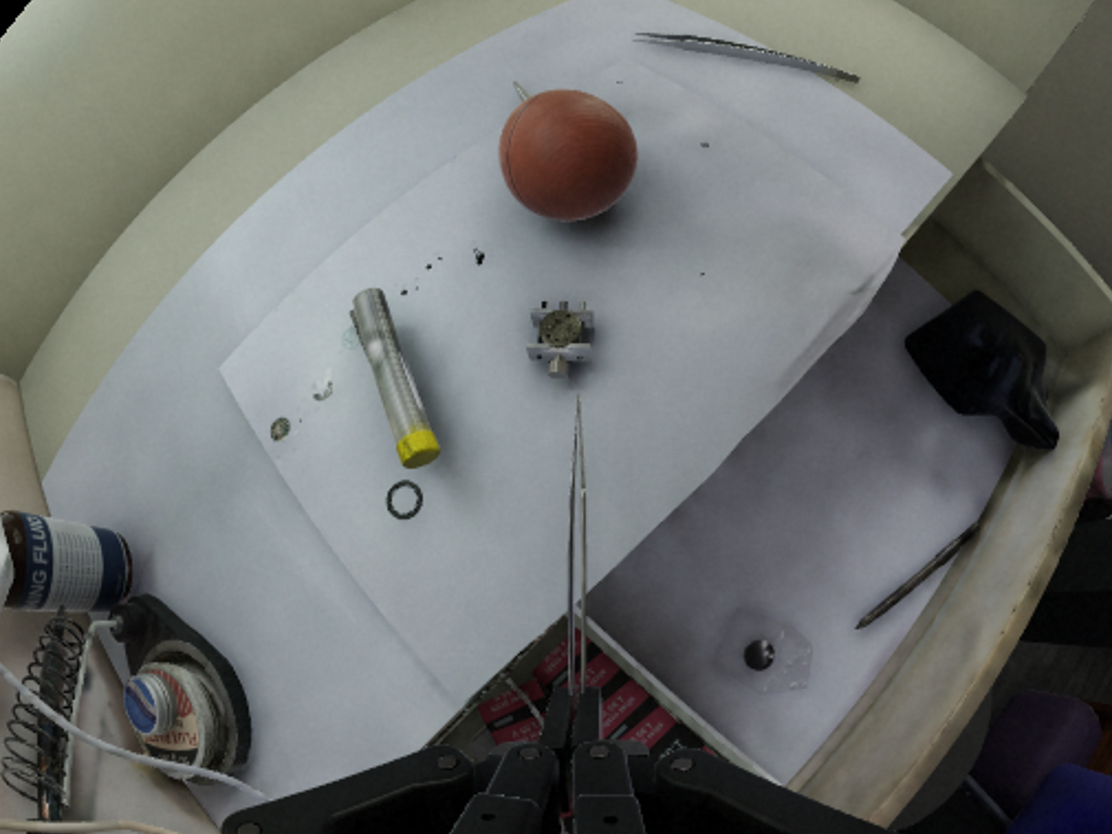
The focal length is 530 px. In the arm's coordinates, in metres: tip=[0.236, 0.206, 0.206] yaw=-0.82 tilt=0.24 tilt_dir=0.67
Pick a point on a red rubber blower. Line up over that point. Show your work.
Red rubber blower: pixel (556, 133)
Going straight down, the gripper lands at: (593, 647)
Offset right in the image: about -0.011 m
Offset up in the image: about 0.208 m
Image right, in the arm's axes = (cos(yaw), sin(yaw)) = (cos(-0.82), sin(-0.82)) = (0.682, -0.731)
Image up, in the arm's axes = (-sin(yaw), cos(yaw)) = (0.731, 0.682)
Move = offset right * image right + offset up * image up = -0.011 * (0.682, -0.731) + 0.208 * (0.731, 0.682) = (0.145, 0.150) m
Goal = tip + move = (0.236, 0.206) + (0.145, 0.150) = (0.381, 0.356) m
Distance to move = sqrt(0.145^2 + 0.150^2) = 0.209 m
Already lined up (within 0.02 m)? 0.209 >= 0.02, so no
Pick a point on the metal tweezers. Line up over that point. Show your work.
Metal tweezers: pixel (668, 40)
Going straight down, the gripper lands at: (593, 647)
Offset right in the image: about 0.049 m
Offset up in the image: about 0.372 m
Image right, in the arm's axes = (cos(yaw), sin(yaw)) = (cos(-0.82), sin(-0.82)) = (0.682, -0.731)
Image up, in the arm's axes = (-sin(yaw), cos(yaw)) = (0.731, 0.682)
Move = offset right * image right + offset up * image up = 0.049 * (0.682, -0.731) + 0.372 * (0.731, 0.682) = (0.305, 0.218) m
Goal = tip + move = (0.236, 0.206) + (0.305, 0.218) = (0.541, 0.424) m
Distance to move = sqrt(0.305^2 + 0.218^2) = 0.375 m
Already lined up (within 0.02 m)? 0.375 >= 0.02, so no
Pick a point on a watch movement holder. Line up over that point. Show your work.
Watch movement holder: pixel (558, 350)
Going straight down, the gripper lands at: (593, 647)
Offset right in the image: about -0.010 m
Offset up in the image: about 0.131 m
Image right, in the arm's axes = (cos(yaw), sin(yaw)) = (cos(-0.82), sin(-0.82)) = (0.682, -0.731)
Image up, in the arm's axes = (-sin(yaw), cos(yaw)) = (0.731, 0.682)
Move = offset right * image right + offset up * image up = -0.010 * (0.682, -0.731) + 0.131 * (0.731, 0.682) = (0.089, 0.097) m
Goal = tip + move = (0.236, 0.206) + (0.089, 0.097) = (0.325, 0.303) m
Distance to move = sqrt(0.089^2 + 0.097^2) = 0.132 m
Already lined up (within 0.02 m)? 0.132 >= 0.02, so no
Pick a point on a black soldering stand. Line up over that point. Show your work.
Black soldering stand: pixel (142, 619)
Going straight down, the gripper lands at: (593, 647)
Offset right in the image: about -0.220 m
Offset up in the image: about 0.012 m
Image right, in the arm's axes = (cos(yaw), sin(yaw)) = (cos(-0.82), sin(-0.82)) = (0.682, -0.731)
Image up, in the arm's axes = (-sin(yaw), cos(yaw)) = (0.731, 0.682)
Move = offset right * image right + offset up * image up = -0.220 * (0.682, -0.731) + 0.012 * (0.731, 0.682) = (-0.141, 0.169) m
Goal = tip + move = (0.236, 0.206) + (-0.141, 0.169) = (0.095, 0.375) m
Distance to move = sqrt((-0.141)^2 + 0.169^2) = 0.220 m
Already lined up (within 0.02 m)? 0.220 >= 0.02, so no
